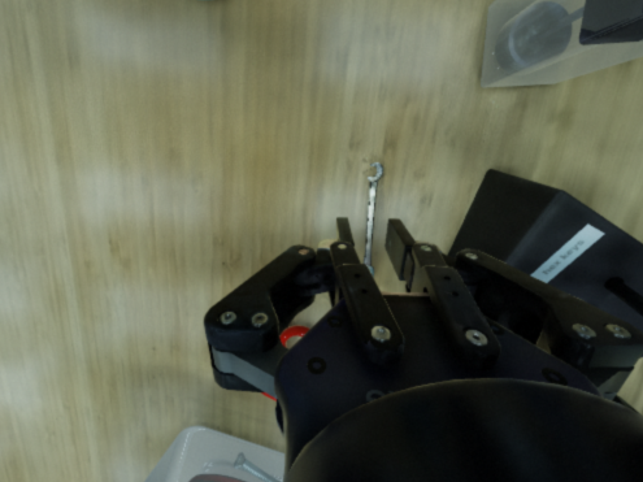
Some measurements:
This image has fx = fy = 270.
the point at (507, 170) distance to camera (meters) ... 0.183
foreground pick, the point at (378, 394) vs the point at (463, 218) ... point at (378, 394)
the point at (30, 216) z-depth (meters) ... 0.203
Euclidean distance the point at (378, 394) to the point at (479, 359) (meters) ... 0.028
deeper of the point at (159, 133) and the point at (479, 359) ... point at (159, 133)
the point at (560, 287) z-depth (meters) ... 0.168
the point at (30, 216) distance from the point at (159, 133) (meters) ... 0.134
